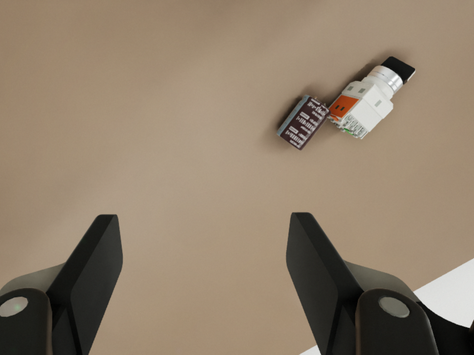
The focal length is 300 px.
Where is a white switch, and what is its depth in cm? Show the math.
Location: (374, 98)
Opposite edges: (359, 81), (390, 111)
Size in the image = √((390 − 359)² + (111 − 81)²) = 43 px
Actual size ≈ 3.8 cm
Depth = focal length × actual size ÷ size in the image = 300 × 3.8 ÷ 43 = 26.5 cm
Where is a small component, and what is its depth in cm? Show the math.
Location: (302, 135)
Opposite edges: (288, 142), (319, 102)
Size in the image = √((319 − 288)² + (142 − 102)²) = 51 px
Actual size ≈ 4.4 cm
Depth = focal length × actual size ÷ size in the image = 300 × 4.4 ÷ 51 = 25.9 cm
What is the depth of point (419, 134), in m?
0.304
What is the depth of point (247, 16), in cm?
26.3
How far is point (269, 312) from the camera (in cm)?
37.6
